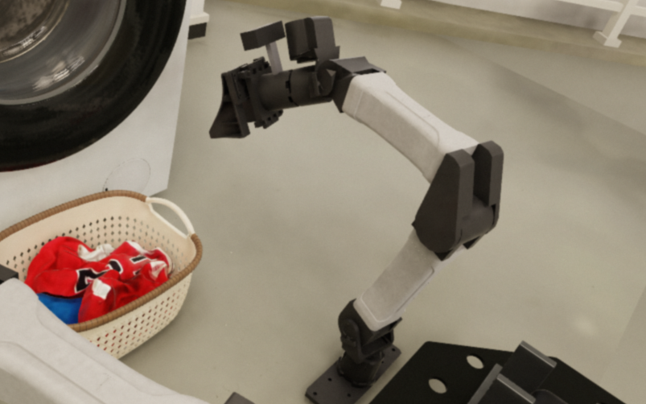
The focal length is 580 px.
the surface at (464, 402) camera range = 79.1cm
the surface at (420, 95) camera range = 199.8cm
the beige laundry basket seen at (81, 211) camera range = 93.7cm
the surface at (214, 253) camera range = 113.4cm
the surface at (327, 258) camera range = 120.6cm
